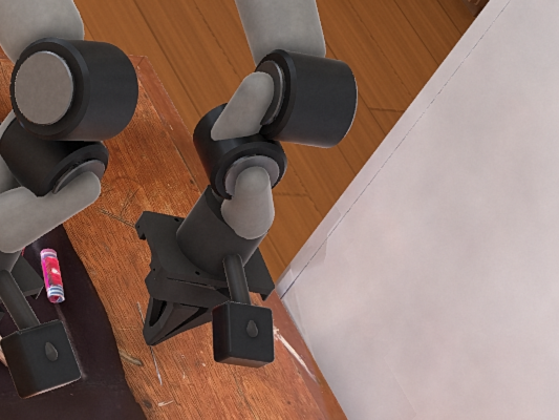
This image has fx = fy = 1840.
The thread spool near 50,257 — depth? ~4.8 feet
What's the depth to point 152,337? ~4.7 feet
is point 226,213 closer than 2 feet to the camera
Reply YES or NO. NO
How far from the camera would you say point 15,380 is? ~3.9 feet
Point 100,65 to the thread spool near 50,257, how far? ~1.2 feet
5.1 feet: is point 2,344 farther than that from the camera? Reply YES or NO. NO
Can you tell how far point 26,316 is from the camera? ~3.9 feet
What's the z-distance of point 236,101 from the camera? ~4.2 feet
